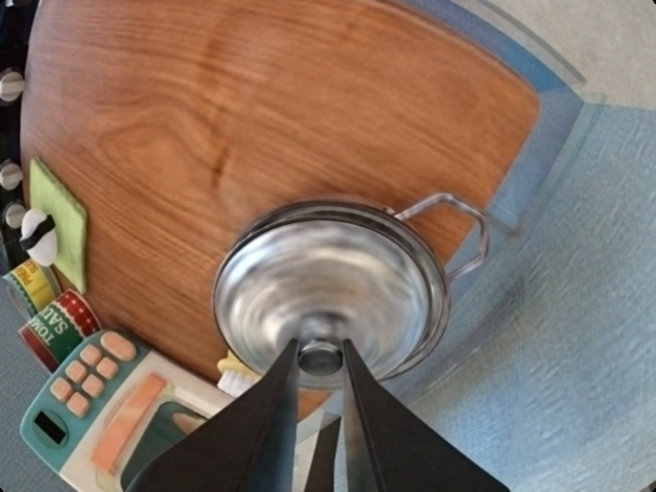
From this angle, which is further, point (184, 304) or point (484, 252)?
point (184, 304)

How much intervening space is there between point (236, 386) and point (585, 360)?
0.877ft

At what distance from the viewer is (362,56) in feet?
0.309

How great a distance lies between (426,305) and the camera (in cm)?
10.5

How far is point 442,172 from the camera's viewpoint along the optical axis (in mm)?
109

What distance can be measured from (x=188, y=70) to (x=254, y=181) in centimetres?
6.8

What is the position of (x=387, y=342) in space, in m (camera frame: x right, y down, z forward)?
(0.023, 0.038, 0.103)

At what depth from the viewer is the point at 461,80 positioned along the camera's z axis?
0.297 feet

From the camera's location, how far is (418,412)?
1.070 ft

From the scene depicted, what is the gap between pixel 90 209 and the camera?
157 millimetres

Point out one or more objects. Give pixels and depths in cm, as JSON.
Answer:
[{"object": "stove knob", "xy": [14, 217], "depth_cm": 16.2}, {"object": "white toy sushi", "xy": [37, 234], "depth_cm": 14.2}, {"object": "green cloth", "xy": [58, 203], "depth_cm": 15.3}]

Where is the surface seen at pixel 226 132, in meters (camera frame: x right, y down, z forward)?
(-0.047, -0.053, 0.118)

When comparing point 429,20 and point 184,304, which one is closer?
point 429,20

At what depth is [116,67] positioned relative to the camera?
108mm

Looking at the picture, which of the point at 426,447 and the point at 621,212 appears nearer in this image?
the point at 426,447

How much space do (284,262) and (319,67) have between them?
80 mm

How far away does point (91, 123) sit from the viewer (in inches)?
4.97

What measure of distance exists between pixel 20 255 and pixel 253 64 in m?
0.369
